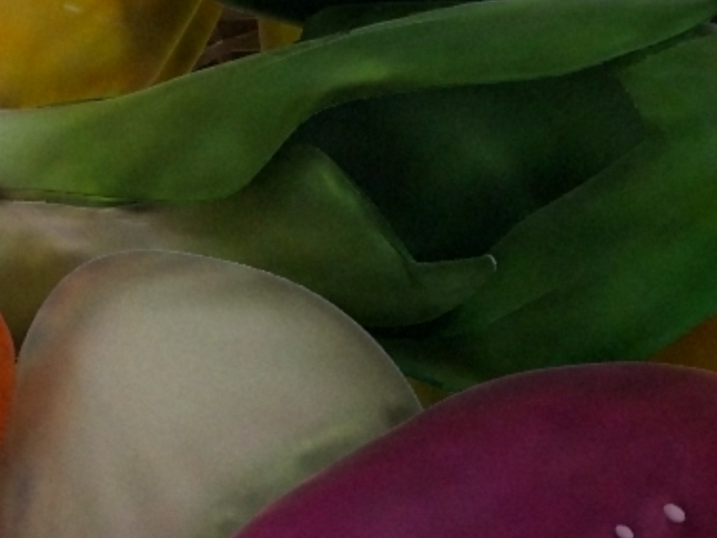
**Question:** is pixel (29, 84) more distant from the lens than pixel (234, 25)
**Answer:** no

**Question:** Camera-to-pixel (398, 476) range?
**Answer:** 13.0 inches

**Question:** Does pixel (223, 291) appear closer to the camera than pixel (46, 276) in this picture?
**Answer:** yes

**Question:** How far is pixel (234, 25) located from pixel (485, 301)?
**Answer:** 5.6 inches

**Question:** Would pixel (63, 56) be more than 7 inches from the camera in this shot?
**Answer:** yes

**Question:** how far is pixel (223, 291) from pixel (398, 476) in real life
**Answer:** 1.8 inches

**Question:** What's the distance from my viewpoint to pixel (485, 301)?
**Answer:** 14.8 inches

